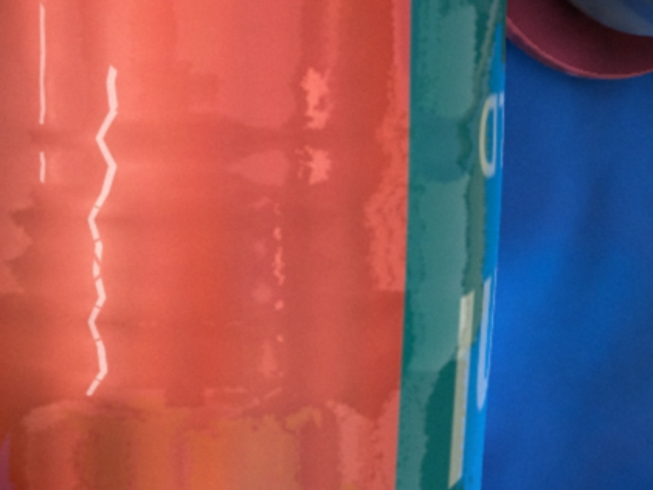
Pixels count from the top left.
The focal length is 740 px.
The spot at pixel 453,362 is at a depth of 2.5 in.
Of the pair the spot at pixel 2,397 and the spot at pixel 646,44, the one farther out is the spot at pixel 646,44.
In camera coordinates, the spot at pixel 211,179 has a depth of 1.9 in.
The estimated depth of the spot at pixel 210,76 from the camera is 1.8 in.
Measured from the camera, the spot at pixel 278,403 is 2.1 in away.
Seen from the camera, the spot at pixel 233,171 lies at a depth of 1.9 in.
